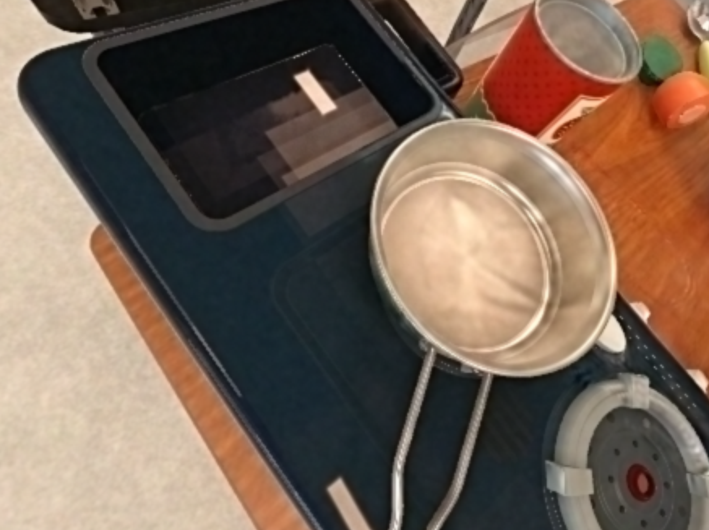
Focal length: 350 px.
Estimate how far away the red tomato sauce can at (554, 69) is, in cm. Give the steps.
Real span ~ 6.2 cm
Edges: (507, 40), (604, 101)
Span in pixels = sqrt((604 - 507)**2 + (101 - 40)**2) = 115 px
Depth = focal length * real span / span in pixels = 350 * 6.2 / 115 = 18.9 cm
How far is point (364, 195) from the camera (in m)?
0.158
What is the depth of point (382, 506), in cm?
12.1
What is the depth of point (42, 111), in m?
0.133
